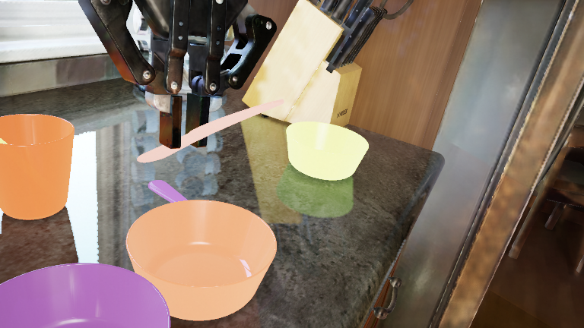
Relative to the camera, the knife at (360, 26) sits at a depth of 66.3 cm.
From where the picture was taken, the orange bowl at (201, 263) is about 38.7 cm away.
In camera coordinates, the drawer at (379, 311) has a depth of 56.2 cm.
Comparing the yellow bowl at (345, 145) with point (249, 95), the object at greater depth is point (249, 95).
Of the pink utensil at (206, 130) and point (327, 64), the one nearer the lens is the pink utensil at (206, 130).
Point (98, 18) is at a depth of 24.3 cm.
